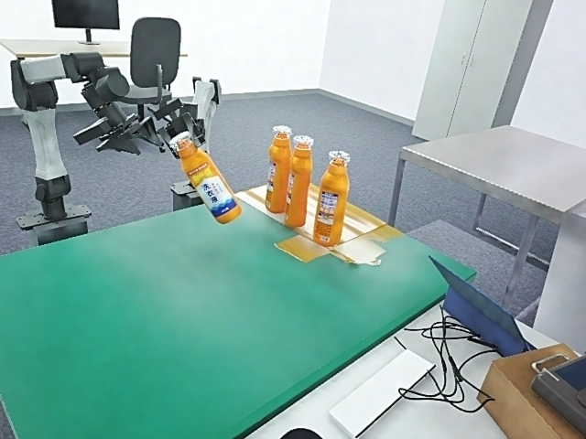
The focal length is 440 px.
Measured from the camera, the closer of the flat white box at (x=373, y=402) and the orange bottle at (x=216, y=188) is the flat white box.
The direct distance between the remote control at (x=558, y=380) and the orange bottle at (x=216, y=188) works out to 3.1 ft.
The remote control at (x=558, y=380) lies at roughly 2.6 ft from the camera.
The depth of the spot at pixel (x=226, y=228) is 4.7 ft.
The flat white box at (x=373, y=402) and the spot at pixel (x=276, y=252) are 1.8 ft apart.
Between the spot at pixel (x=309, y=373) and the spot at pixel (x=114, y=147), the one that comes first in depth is the spot at pixel (x=309, y=373).
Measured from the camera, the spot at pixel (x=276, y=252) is 4.4 ft away.
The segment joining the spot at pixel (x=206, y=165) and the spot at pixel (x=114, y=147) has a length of 0.8 ft.
